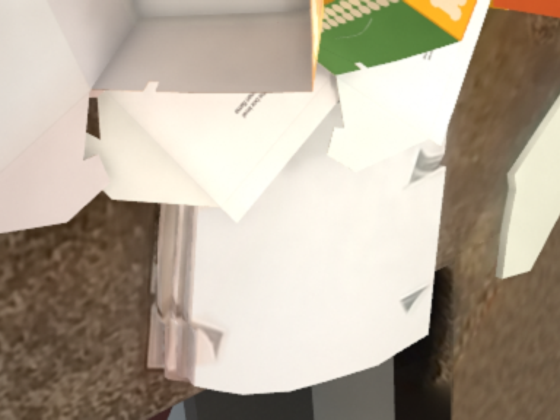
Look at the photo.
[INFO] the spot at pixel (x=304, y=86) depth from viewpoint: 11 in
[INFO] depth of the spot at pixel (x=242, y=108): 16 in
[INFO] depth reading for the spot at pixel (x=37, y=168): 12 in
[INFO] camera depth of the spot at pixel (x=442, y=99): 20 in
[INFO] farther item, the spot at pixel (x=51, y=156) vs the spot at pixel (x=304, y=129): the spot at pixel (x=304, y=129)
[INFO] estimated depth of the spot at pixel (x=9, y=15): 10 in
[INFO] line length the spot at pixel (x=37, y=168) to the spot at pixel (x=304, y=86): 5 in
